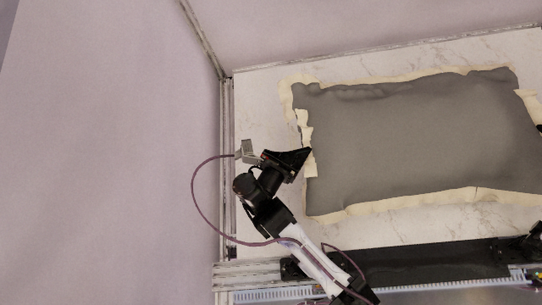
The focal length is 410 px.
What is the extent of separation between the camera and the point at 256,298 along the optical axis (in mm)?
1248

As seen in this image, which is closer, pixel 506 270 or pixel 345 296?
pixel 345 296

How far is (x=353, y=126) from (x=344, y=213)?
218mm

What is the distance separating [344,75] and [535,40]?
25.82 inches

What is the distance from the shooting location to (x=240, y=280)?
1277 millimetres

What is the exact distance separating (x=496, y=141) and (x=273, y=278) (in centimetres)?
73.0

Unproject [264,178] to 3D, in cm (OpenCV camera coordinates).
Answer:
(-1.5, 6.2, 98.2)

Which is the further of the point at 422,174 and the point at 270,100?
the point at 270,100

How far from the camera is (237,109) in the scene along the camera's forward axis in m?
1.52

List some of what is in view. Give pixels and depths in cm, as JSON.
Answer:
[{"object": "grey pillowcase", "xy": [421, 154], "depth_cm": 101.0}]

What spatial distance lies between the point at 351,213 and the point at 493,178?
371 millimetres

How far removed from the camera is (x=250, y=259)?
1298mm

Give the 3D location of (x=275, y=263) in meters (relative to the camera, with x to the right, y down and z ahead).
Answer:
(0.014, 0.346, 1.278)

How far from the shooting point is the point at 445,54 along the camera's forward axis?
1.45 m

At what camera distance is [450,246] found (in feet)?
3.95

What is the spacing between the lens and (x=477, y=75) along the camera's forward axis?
1.17 m

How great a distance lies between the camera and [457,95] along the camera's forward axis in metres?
1.05

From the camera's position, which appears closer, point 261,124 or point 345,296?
point 345,296
